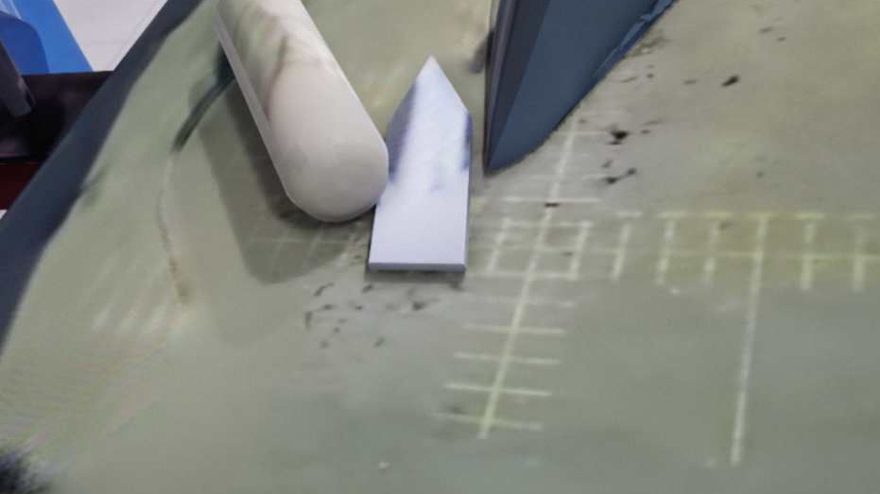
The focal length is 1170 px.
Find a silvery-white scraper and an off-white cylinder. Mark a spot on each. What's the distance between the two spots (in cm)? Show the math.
Silvery-white scraper: at (426, 120), depth ≈ 39.7 cm
Off-white cylinder: at (303, 78), depth ≈ 38.4 cm
Offset across the image ≈ 4.4 cm
Depth offset = 39.7 - 38.4 = 1.3 cm
Distance = sqrt(offset across the image^2 + depth offset^2) = sqrt(4.4^2 + 1.3^2) = 4.6 cm
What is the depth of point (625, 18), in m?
0.401
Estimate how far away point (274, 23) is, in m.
0.418
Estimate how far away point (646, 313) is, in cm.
31.1
